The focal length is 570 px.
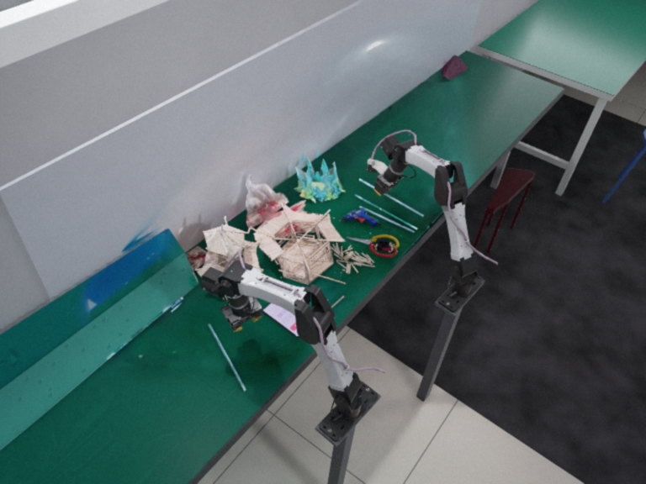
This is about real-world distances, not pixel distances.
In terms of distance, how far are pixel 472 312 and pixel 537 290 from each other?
1.332 ft

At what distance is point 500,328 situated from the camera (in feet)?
9.357

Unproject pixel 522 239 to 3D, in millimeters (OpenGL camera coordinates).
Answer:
(1146, 12, -3288)

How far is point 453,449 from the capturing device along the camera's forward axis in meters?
2.417

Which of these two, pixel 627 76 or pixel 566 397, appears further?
pixel 627 76

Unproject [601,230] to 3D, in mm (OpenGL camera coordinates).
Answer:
(1641, 67, -3374)

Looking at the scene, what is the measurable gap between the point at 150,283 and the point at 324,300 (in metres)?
0.703

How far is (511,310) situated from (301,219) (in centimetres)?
141.5

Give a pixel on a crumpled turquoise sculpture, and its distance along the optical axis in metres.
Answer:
[324,179], 2.323 metres

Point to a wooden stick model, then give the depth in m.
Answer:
(301,276), 2.045 m

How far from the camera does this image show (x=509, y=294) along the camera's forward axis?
3006mm

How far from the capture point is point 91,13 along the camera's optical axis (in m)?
1.264

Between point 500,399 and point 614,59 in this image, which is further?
point 614,59

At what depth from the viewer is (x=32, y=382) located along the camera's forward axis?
1624 mm

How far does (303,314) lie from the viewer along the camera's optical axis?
54.72 inches

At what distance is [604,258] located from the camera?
10.566 feet

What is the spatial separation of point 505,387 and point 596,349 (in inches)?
21.51

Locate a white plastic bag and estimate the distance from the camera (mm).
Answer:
(258, 207), 2191 mm

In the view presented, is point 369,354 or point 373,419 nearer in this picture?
point 373,419

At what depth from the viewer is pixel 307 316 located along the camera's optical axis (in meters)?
1.398

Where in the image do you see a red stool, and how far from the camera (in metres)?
(511,186), 2.965 metres
